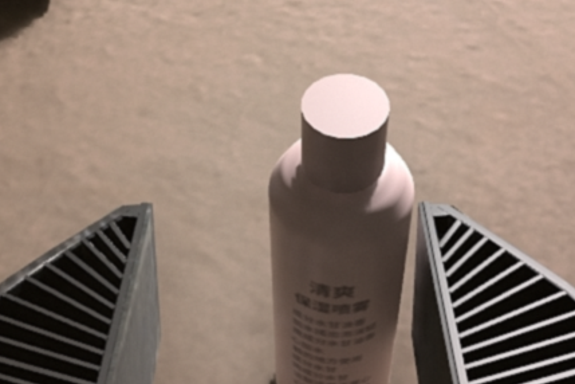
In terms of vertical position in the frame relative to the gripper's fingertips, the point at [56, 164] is further up.
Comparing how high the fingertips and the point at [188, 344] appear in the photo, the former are higher.
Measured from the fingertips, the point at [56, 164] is 0.08 metres away.
